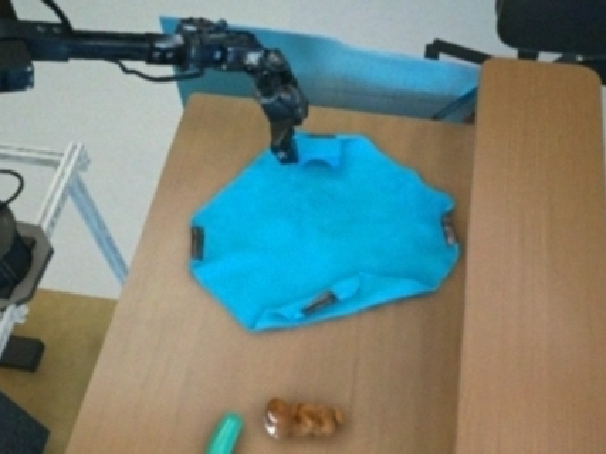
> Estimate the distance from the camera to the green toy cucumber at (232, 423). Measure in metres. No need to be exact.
The green toy cucumber at (232, 423) sits 0.75 m from the camera.
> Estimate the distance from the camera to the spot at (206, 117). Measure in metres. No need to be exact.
The spot at (206, 117) sits 1.01 m from the camera.
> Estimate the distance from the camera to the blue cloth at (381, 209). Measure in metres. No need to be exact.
The blue cloth at (381, 209) sits 0.91 m from the camera.
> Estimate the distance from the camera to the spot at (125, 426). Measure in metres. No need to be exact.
The spot at (125, 426) sits 0.78 m from the camera.
